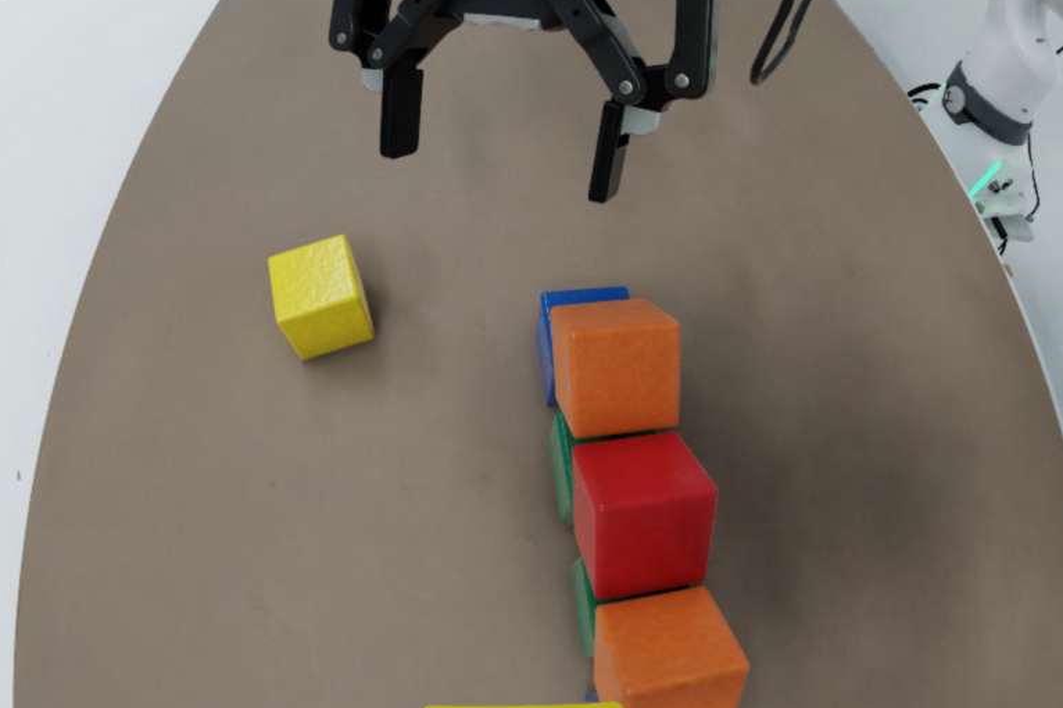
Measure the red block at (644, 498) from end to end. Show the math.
Real size ≈ 6.5 cm
Edge pixels: (636, 437), (656, 589)
Size in pixels = √((656 - 636)² + (589 - 437)²) = 153 px
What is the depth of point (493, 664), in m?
0.283
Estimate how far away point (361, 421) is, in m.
0.335
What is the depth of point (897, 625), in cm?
27.8
